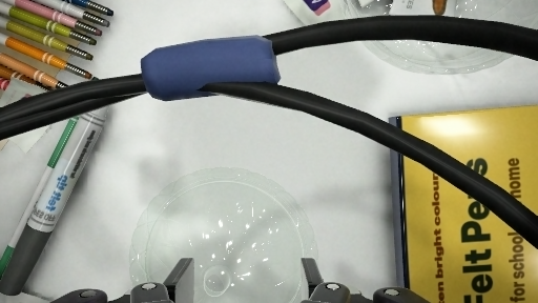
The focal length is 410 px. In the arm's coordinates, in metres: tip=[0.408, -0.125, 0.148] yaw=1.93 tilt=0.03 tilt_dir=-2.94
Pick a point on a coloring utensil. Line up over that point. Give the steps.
Coloring utensil: pixel (73, 51)
Spot straight below the gripper: (252, 250)
Gap right in the image ≈ -0.117 m
Gap up in the image ≈ 0.123 m
Image right, in the arm's axes = (cos(yaw), sin(yaw)) = (cos(1.93), sin(1.93)) = (-0.352, 0.936)
Image up, in the arm's axes = (-sin(yaw), cos(yaw)) = (-0.936, -0.352)
Move = gap right * image right + gap up * image up = -0.117 * (-0.352, 0.936) + 0.123 * (-0.936, -0.352) = (-0.074, -0.153) m
New position = tip + move = (0.408, -0.125) + (-0.074, -0.153) = (0.334, -0.278) m
Length of the move = sqrt((-0.074)^2 + (-0.153)^2) = 0.170 m
Lined up before moving (within 0.02 m)? 0.170 >= 0.02, so no
